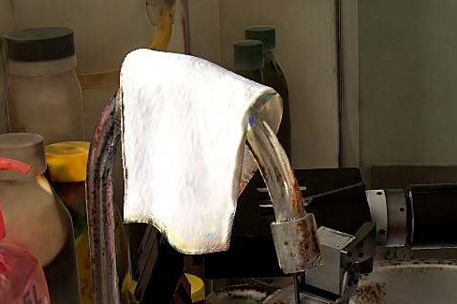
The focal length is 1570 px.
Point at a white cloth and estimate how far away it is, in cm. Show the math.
Location: (174, 107)
Edge pixels: (120, 125), (249, 179)
Apparent size = sqrt((249 - 120)**2 + (179 - 125)**2) = 140 px
Real size ~ 9.9 cm
Distance = focal length * real size / apparent size = 1570 * 9.9 / 140 = 111.0 cm
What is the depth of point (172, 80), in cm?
104.9
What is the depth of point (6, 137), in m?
1.339
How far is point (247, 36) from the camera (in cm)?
167.0
